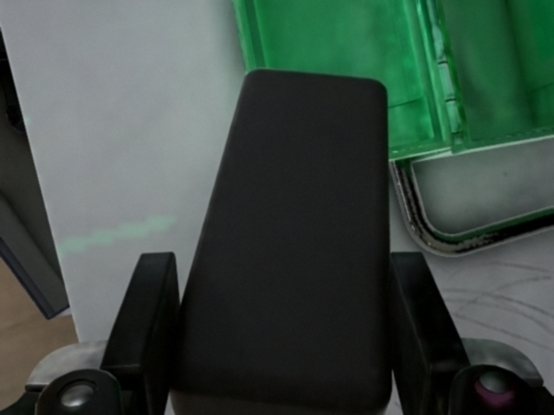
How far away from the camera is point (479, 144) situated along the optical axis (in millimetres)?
228

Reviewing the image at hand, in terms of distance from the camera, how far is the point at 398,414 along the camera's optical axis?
274mm

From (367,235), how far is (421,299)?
31 mm

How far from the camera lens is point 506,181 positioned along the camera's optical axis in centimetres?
29.7

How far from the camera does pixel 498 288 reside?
0.952 feet

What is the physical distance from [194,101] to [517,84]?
164mm

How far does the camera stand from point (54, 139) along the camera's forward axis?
25.4 centimetres

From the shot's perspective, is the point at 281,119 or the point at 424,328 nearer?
the point at 424,328

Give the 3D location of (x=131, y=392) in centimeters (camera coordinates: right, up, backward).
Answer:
(-2.3, -2.9, -9.3)

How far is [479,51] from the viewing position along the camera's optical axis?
0.296 meters

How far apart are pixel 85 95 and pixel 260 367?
185 millimetres

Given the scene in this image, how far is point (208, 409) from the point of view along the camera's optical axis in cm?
11.8

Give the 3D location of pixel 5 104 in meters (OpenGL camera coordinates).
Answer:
(-0.208, 0.079, -0.451)

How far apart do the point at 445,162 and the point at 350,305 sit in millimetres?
185

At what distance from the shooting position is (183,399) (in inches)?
4.57

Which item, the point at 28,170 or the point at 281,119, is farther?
the point at 28,170

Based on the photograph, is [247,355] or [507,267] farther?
[507,267]
